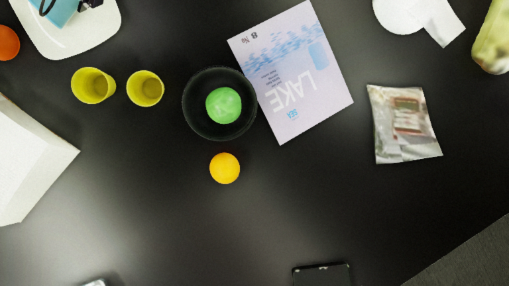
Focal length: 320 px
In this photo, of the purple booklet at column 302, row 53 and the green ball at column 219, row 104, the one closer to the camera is the green ball.
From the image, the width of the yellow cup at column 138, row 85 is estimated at 78 mm.
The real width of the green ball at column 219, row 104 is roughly 76 mm.
